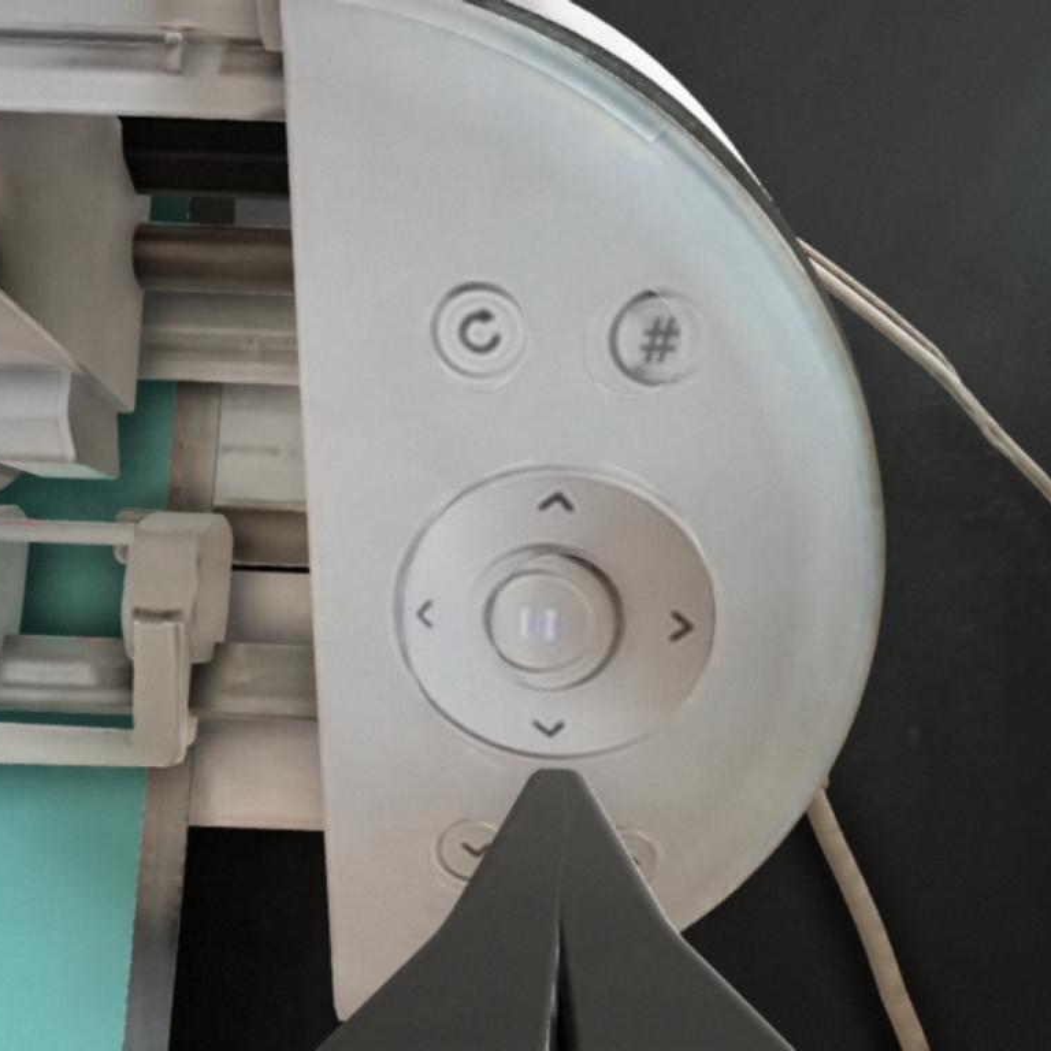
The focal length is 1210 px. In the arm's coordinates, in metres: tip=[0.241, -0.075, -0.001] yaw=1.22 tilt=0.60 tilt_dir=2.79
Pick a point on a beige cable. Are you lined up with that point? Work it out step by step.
Beige cable: pixel (851, 876)
Spot straight below the gripper: (554, 779)
Offset right in the image ≈ 0.054 m
Offset up in the image ≈ -0.022 m
Image right, in the arm's axes = (cos(yaw), sin(yaw)) = (cos(1.22), sin(1.22)) = (0.344, 0.939)
Image up, in the arm's axes = (-sin(yaw), cos(yaw)) = (-0.939, 0.344)
Move = offset right × image right + offset up × image up = 0.054 × (0.344, 0.939) + (-0.022) × (-0.939, 0.344) = (0.039, 0.043) m
Target = tip + move = (0.241, -0.075) + (0.039, 0.043) = (0.280, -0.032) m
Distance to move = √(0.039² + 0.043²) = 0.058 m
Lined up (within 0.02 m)? 0.058 ≥ 0.02, so no
